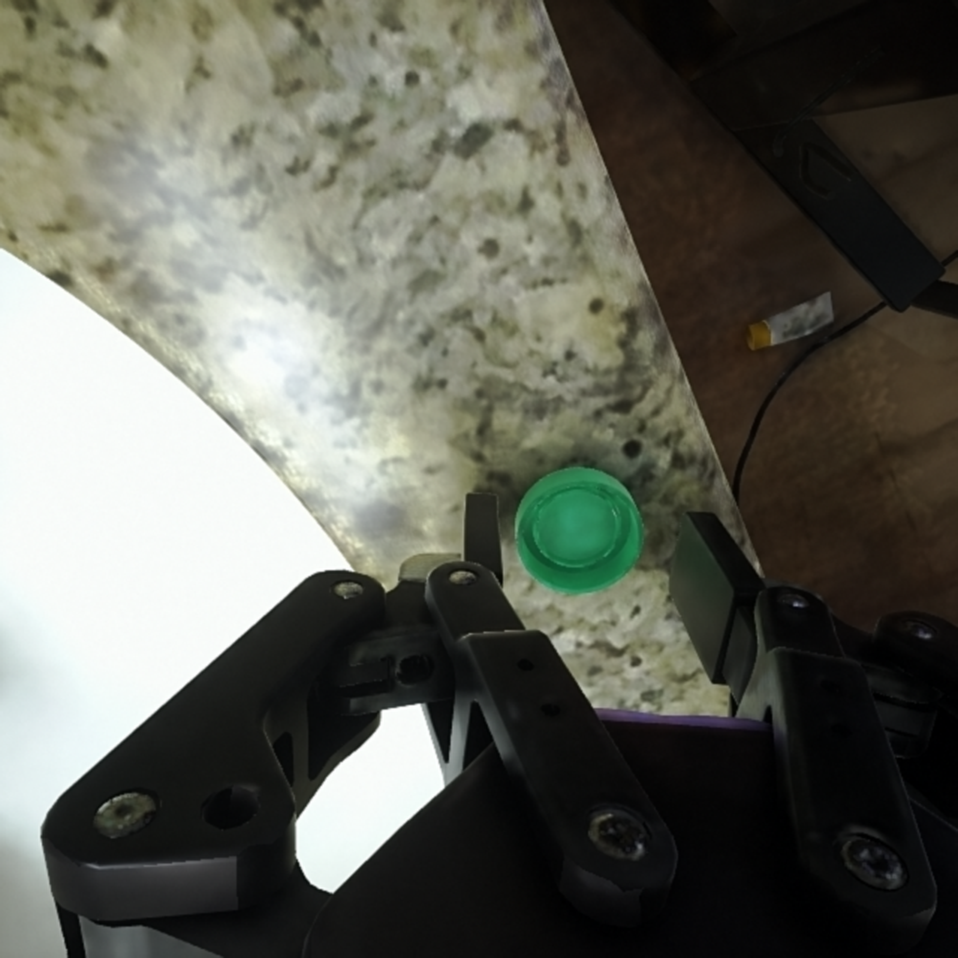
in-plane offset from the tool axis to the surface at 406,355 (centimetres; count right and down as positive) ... [-4.1, -4.0]
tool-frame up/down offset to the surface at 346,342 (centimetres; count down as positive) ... -4.3
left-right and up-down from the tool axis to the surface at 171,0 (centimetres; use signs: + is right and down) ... [-8.3, -10.9]
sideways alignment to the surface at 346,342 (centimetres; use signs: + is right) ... -5.4
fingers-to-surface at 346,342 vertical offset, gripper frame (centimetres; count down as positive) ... -4.3
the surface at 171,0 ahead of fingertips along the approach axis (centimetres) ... 1.1
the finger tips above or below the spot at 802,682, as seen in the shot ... above
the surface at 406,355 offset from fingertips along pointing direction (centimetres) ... 1.1
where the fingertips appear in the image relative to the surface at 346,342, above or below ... below
